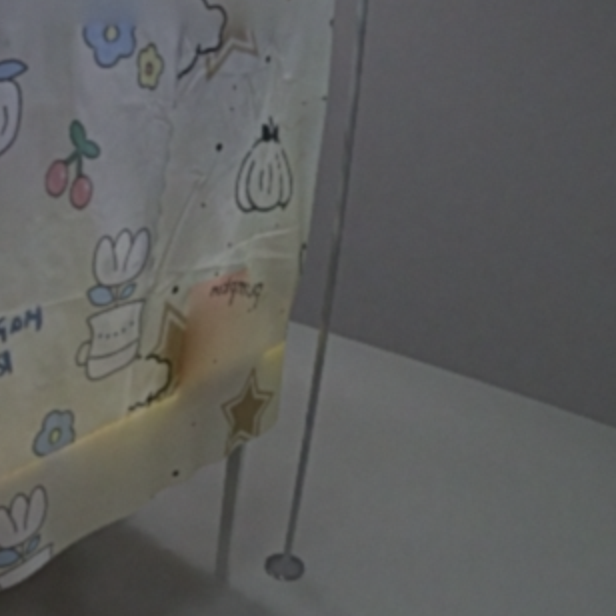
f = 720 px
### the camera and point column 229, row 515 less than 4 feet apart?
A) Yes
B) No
B

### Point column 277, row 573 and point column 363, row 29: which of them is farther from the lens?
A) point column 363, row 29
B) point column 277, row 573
B

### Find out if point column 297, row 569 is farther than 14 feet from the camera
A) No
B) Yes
A

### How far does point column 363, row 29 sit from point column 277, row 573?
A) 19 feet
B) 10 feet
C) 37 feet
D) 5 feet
D

